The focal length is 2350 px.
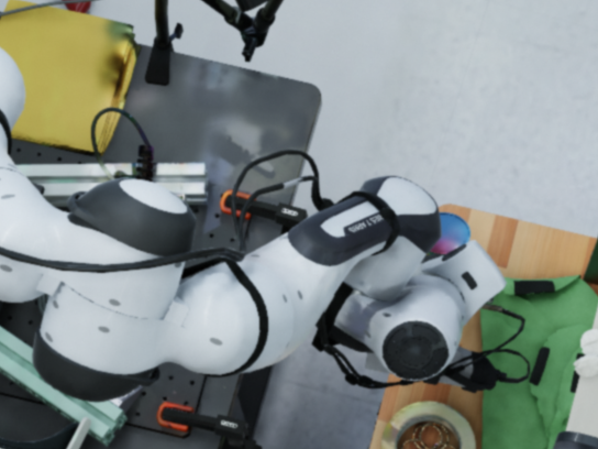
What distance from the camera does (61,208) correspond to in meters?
2.780

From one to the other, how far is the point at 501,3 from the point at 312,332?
0.603 meters

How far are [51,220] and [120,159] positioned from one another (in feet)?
2.054

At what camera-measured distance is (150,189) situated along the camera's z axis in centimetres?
217.5

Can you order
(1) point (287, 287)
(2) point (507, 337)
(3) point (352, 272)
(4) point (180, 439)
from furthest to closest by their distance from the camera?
(2) point (507, 337) > (4) point (180, 439) > (3) point (352, 272) > (1) point (287, 287)

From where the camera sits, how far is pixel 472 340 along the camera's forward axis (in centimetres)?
286.7

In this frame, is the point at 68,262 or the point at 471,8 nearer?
the point at 68,262

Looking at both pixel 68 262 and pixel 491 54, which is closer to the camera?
pixel 68 262

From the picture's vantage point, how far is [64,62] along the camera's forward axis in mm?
2836

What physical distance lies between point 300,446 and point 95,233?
1.318 meters

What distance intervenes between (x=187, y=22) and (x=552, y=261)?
975 millimetres

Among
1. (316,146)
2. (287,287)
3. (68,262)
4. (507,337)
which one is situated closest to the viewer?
(68,262)

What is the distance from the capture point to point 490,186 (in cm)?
354.1

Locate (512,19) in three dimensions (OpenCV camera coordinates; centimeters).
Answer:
(33.1, -31.7, 362.9)

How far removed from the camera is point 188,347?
2207 mm

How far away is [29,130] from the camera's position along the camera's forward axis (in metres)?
2.809

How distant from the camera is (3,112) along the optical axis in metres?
2.366

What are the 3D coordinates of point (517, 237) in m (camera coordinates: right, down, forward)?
(0.271, 0.016, 2.907)

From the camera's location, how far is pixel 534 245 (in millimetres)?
2902

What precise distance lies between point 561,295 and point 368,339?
0.465 m

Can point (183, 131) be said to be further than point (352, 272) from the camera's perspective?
Yes

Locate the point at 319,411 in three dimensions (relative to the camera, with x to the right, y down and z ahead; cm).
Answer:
(3.0, 27.3, 344.2)

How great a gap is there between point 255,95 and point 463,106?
0.820m
